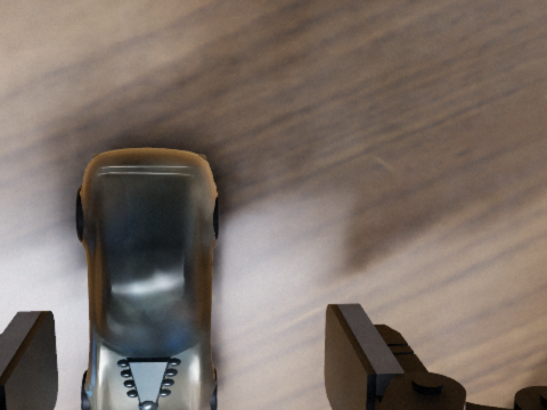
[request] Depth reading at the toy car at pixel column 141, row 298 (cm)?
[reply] The camera is 16.4 cm from the toy car at pixel column 141, row 298.
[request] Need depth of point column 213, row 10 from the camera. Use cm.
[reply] The depth is 17.5 cm.
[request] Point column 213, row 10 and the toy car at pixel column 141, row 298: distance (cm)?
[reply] Somewhere around 7.4 cm.
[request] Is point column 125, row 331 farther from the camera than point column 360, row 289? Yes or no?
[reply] No
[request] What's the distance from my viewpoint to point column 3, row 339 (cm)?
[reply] 13.0 cm.
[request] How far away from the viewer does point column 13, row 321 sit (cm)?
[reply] It's 13.9 cm away.
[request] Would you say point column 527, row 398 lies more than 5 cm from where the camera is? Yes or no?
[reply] Yes
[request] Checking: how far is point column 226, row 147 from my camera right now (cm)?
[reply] It's about 18.2 cm away.
